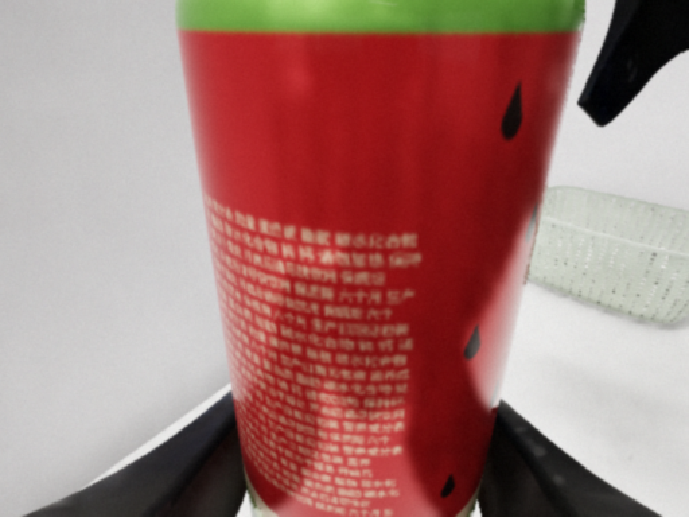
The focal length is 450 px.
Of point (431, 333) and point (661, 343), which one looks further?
point (661, 343)

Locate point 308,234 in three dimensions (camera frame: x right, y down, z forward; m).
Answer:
(-0.004, -0.003, 0.054)

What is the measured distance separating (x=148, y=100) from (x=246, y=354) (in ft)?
0.816

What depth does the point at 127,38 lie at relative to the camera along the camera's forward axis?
0.250 metres

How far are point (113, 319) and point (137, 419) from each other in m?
0.089

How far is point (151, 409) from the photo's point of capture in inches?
13.40

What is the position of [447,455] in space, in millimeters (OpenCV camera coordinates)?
(17, 33, 75)

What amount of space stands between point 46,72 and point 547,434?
0.410 meters

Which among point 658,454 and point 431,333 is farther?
point 658,454

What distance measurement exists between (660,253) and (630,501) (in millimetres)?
461

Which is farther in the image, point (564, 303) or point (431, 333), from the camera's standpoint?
point (564, 303)

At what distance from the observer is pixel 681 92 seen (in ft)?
1.856

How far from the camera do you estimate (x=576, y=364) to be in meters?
0.432

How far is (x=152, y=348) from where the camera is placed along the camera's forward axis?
32.5 cm

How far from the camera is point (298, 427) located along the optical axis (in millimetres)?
71

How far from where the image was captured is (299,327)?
6.1cm

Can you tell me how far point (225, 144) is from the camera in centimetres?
5.5
